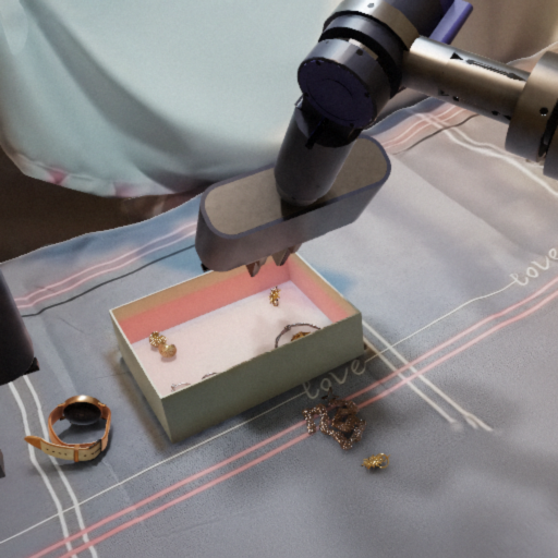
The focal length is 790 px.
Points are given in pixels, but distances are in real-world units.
the point at [267, 292] to the point at [319, 108] dist: 37.4 cm
camera-nearest of the watch near [86, 410] and the point at [307, 174]: the point at [307, 174]
the point at [267, 292] depth (from camera): 85.5 cm
distance the point at [313, 344] to the watch near [86, 410]: 21.5 cm
